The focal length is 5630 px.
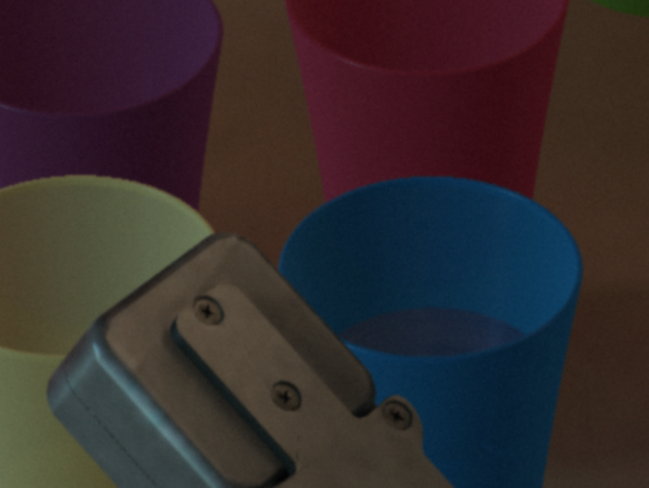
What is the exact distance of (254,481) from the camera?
963mm

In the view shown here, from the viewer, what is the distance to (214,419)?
3.169 ft

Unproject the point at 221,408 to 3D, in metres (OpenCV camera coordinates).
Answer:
(-0.018, 0.028, 0.968)

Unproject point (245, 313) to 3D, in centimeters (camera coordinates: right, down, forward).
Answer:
(-1.4, 1.2, 97.6)

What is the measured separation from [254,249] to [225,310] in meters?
0.017

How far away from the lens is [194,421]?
0.964 meters

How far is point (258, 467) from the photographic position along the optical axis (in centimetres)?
96.5

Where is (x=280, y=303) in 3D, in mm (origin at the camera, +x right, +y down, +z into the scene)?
(-8, 10, 984)

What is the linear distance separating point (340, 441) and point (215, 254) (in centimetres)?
4.1

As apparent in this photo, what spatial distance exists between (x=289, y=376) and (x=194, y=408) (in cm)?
1.9

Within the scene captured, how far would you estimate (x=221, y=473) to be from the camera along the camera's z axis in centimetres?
96.1

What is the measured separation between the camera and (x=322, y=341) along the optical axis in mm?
984

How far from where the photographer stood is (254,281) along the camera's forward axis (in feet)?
3.230

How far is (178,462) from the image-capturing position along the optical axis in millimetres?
964

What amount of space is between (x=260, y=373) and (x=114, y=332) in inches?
1.03

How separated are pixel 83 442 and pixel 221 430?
0.028 metres

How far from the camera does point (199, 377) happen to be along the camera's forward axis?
969mm
